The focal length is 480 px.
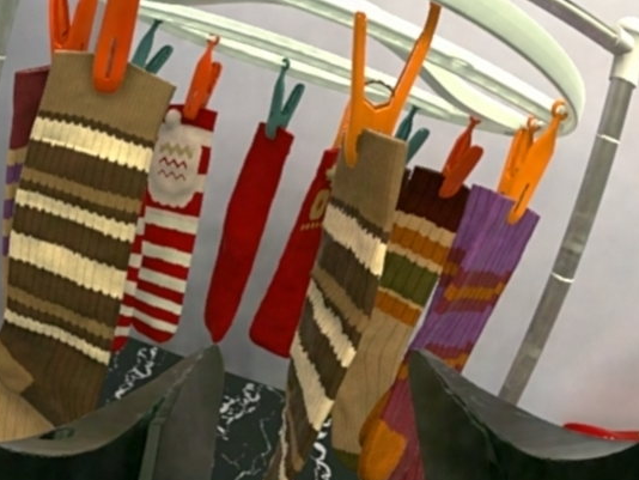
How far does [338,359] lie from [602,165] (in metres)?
0.321

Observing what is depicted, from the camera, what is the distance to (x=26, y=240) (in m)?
0.220

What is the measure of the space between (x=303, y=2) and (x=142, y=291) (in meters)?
0.342

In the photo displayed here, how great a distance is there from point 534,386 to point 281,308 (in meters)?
0.426

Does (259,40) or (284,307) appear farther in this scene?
(284,307)

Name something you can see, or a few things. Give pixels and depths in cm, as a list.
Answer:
- purple striped sock [391, 442]: 29.2 cm
- brown striped sock [309, 377]: 19.7 cm
- red sock [230, 267]: 51.1 cm

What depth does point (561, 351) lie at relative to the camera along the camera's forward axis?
0.649 meters

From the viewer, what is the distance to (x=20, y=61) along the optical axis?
427 millimetres

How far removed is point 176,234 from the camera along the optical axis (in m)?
0.449

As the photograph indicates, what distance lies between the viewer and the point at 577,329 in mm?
639

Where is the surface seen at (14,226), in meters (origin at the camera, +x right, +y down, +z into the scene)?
(-0.156, -0.011, 0.216)

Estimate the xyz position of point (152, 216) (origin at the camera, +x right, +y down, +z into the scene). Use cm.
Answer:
(-16.0, -2.5, 44.8)

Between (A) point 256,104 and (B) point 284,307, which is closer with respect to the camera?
(B) point 284,307

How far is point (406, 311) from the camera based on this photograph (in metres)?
0.443

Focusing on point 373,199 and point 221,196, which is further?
point 221,196

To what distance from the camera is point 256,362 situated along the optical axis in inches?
27.19

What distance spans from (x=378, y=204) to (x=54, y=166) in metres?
0.157

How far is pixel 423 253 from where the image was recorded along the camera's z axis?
0.433m
